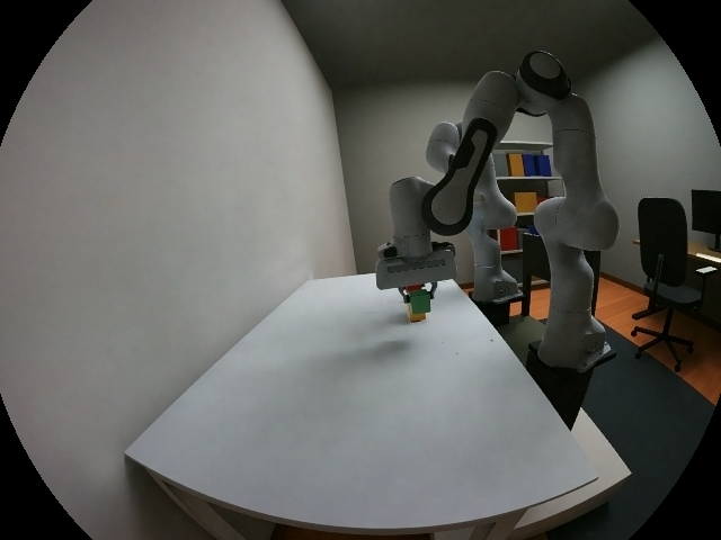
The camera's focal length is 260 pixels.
Relative to the camera, the spot at pixel (x=559, y=217) sits at a depth of 431 millimeters.
From the look of it, the spot at pixel (x=344, y=419) is 392 millimeters from the camera.
The estimated depth of the green block at pixel (x=419, y=304) from the camera is 616 millimeters.
